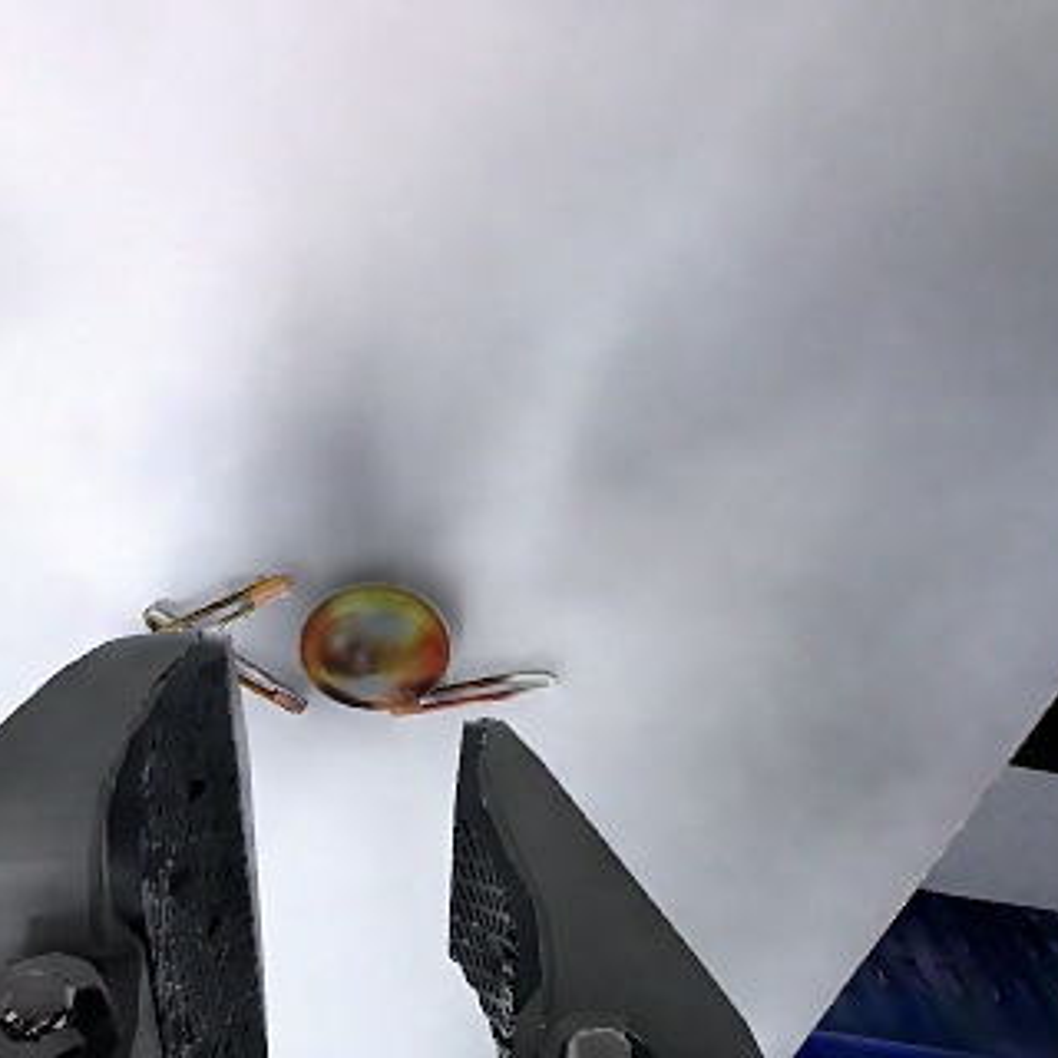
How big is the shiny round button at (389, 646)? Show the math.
Real size ≈ 1.9 cm
Endpoints: (298, 646), (449, 646)
Size in pixels = 449 - 298 = 151 px
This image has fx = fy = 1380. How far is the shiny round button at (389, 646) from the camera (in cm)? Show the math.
Depth = focal length × real size / size in pixels = 1380 × 1.9 / 151 = 17.4 cm
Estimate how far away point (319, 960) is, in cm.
22.0
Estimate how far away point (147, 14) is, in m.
0.137
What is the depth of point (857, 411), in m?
0.162
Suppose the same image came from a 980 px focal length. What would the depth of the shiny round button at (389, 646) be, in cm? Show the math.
Depth = focal length × real size / size in pixels = 980 × 1.9 / 151 = 12.3 cm
